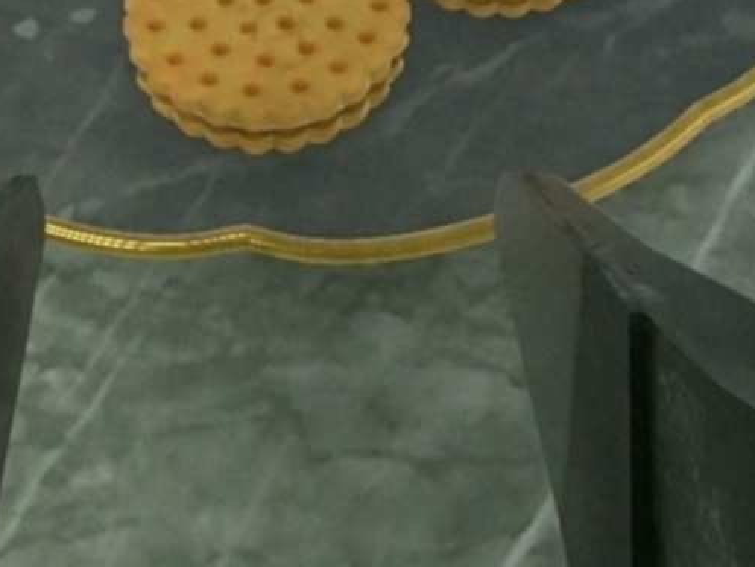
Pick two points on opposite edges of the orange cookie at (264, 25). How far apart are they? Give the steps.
Real size: about 4.7 cm
Endpoints: (124, 32), (410, 18)
Size in pixels = sqrt((410 - 124)^2 + (32 - 18)^2) = 286 px
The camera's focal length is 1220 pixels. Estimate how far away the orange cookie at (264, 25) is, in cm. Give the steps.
Depth = focal length * real size / size in pixels = 1220 * 4.7 / 286 = 20.0 cm
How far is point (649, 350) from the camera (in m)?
0.09
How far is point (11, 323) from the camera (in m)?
0.14
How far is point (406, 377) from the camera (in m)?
0.21
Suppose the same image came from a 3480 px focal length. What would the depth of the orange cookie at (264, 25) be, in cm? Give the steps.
Depth = focal length * real size / size in pixels = 3480 * 4.7 / 286 = 57.2 cm
